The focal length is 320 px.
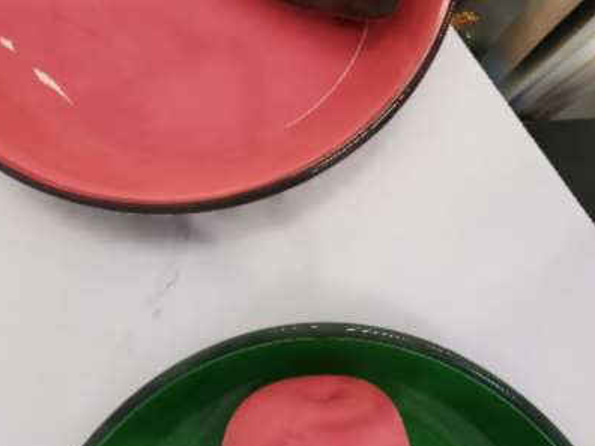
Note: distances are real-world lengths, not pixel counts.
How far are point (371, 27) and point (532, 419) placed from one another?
18.3cm

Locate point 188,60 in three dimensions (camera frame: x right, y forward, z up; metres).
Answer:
(-0.053, 0.164, 0.082)

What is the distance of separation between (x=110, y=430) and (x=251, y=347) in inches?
2.23

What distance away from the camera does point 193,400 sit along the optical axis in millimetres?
138

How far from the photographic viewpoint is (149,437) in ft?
0.45

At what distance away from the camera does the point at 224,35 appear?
163 millimetres

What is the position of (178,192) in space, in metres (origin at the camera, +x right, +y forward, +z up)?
(-0.047, 0.132, 0.013)

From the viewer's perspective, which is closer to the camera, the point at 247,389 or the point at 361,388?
the point at 361,388

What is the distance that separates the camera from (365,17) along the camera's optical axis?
0.14m

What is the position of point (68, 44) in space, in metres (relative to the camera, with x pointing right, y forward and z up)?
(-0.116, 0.172, 0.093)

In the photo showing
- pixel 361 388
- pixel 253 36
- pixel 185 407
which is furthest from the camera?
pixel 253 36

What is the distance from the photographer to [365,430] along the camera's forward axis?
91 mm

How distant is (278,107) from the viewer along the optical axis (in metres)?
0.16

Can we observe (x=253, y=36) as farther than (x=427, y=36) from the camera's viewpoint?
Yes

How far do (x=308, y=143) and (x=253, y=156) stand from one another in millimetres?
28

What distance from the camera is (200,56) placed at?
0.16 m

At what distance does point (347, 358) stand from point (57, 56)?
8.10 inches

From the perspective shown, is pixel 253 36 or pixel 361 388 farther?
pixel 253 36

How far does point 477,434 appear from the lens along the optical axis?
0.13m

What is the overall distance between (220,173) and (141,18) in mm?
95

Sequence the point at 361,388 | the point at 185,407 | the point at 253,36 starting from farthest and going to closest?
1. the point at 253,36
2. the point at 185,407
3. the point at 361,388

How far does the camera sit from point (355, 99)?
0.15 meters

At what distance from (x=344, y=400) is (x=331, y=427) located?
15 millimetres
